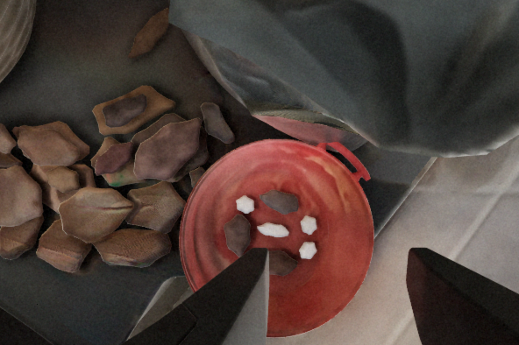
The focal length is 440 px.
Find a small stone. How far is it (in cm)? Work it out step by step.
Location: (286, 206)
Edges: (259, 196), (298, 207)
Span in the image = √((298 − 259)² + (207 − 196)²) = 41 px
True span ≈ 3.2 cm
Depth = focal length × true span ÷ span in the image = 440 × 3.2 ÷ 41 = 34.3 cm
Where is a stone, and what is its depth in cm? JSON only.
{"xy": [241, 235], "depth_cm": 33.7}
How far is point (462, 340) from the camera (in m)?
0.079
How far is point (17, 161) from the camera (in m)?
0.307
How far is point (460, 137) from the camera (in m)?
0.193
